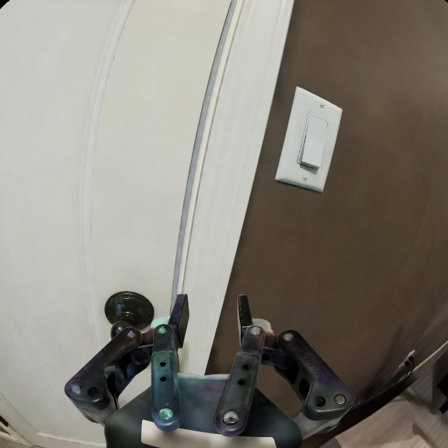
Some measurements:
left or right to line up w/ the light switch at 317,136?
Pretty sure it's right.
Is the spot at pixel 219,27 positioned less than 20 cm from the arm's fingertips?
no
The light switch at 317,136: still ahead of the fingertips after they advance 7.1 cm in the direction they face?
yes
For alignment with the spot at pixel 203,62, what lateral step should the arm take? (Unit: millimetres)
Around 13 mm to the left.
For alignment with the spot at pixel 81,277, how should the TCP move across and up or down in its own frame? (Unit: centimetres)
In gripper coordinates, pointing the fingers straight at the spot at pixel 81,277 calls for a shift of 17.8 cm to the left and 2.7 cm down.
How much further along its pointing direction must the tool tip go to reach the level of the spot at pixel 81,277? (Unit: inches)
The spot at pixel 81,277: 3.0 in.
